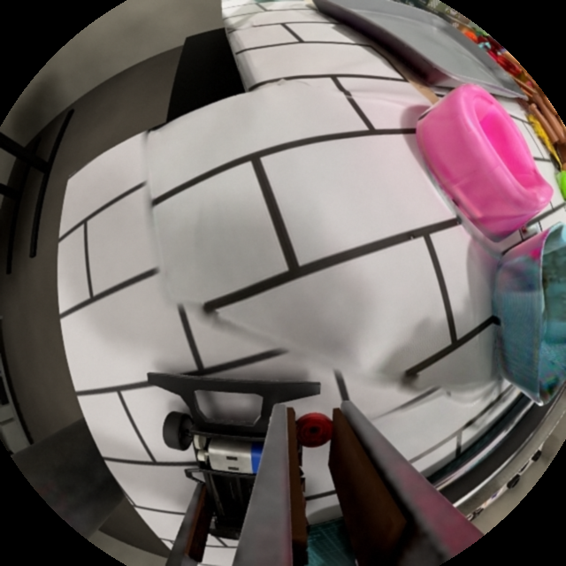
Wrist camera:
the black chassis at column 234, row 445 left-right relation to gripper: Left
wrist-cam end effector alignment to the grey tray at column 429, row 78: Right 12.5 centimetres, up 24.2 centimetres
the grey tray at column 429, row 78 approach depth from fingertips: 2.2 centimetres
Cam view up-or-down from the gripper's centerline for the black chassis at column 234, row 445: Down
